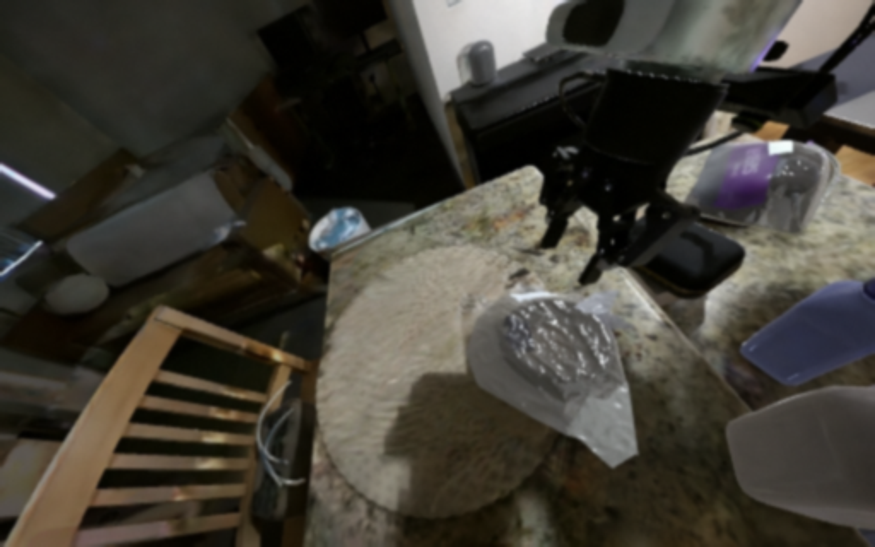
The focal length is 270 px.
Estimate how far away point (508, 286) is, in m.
0.41
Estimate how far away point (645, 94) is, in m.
0.18
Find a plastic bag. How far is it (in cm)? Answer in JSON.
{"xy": [575, 390], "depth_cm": 28.2}
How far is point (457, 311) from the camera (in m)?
0.41
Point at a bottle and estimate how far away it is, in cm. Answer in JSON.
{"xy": [795, 342], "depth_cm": 29.8}
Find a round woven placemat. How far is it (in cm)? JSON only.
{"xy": [470, 455], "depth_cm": 30.0}
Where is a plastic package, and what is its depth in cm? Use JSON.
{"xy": [752, 188], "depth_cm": 44.8}
